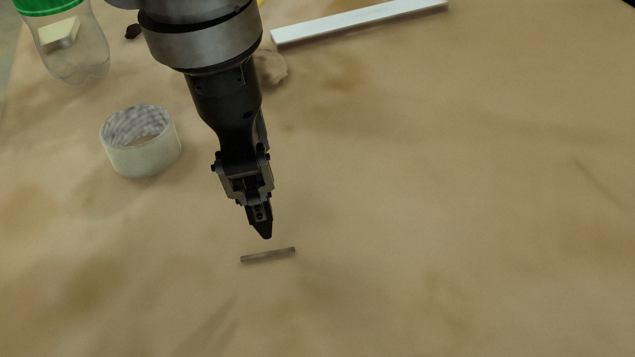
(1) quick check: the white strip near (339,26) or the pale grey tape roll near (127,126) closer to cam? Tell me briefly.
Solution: It looks like the pale grey tape roll is nearer.
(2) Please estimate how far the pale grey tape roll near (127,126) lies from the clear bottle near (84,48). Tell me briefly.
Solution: 160 millimeters or so.
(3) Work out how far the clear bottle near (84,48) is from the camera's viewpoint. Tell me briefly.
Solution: Depth: 729 millimeters.
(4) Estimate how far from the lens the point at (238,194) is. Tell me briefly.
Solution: Somewhere near 411 millimeters.
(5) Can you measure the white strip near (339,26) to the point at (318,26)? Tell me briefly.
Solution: About 32 millimeters, straight-line.
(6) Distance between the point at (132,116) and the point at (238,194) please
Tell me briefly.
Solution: They're about 300 millimeters apart.
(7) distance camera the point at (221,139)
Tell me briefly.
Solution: Roughly 382 millimeters.
